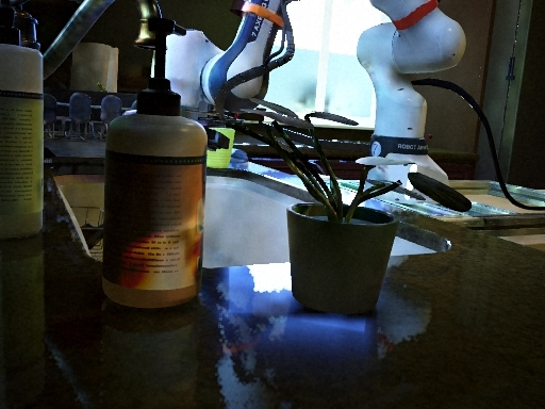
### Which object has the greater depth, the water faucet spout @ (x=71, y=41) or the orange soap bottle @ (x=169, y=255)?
The water faucet spout

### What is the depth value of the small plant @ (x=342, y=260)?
35.7 cm

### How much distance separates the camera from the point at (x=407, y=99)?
114.2 cm

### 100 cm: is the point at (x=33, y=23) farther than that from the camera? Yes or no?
No

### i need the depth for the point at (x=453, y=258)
54.8 cm

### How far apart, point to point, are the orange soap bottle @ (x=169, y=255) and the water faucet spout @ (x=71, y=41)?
38.4 cm

